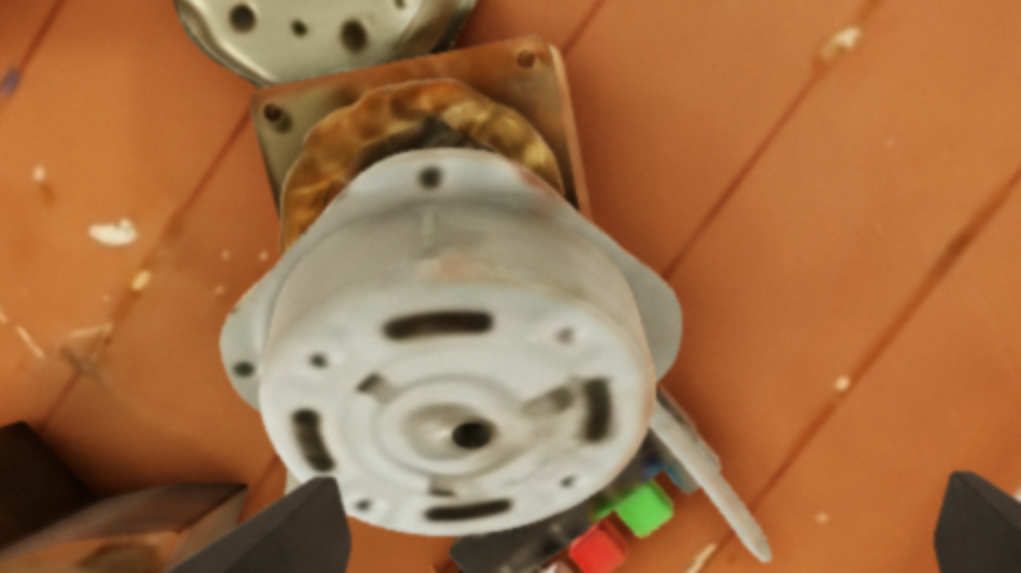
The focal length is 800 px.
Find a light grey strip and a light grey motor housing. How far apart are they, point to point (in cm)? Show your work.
Light grey strip: pixel (691, 450), depth ≈ 21.5 cm
Light grey motor housing: pixel (411, 300), depth ≈ 14.6 cm
Difference across the image ≈ 6.9 cm
Depth difference = 21.5 - 14.6 = 6.9 cm
Total distance = √(difference across the image² + depth difference²) = √(6.9² + 6.9²) = 9.8 cm
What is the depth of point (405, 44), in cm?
20.3
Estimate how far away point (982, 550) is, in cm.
9.9
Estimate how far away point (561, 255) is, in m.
0.160
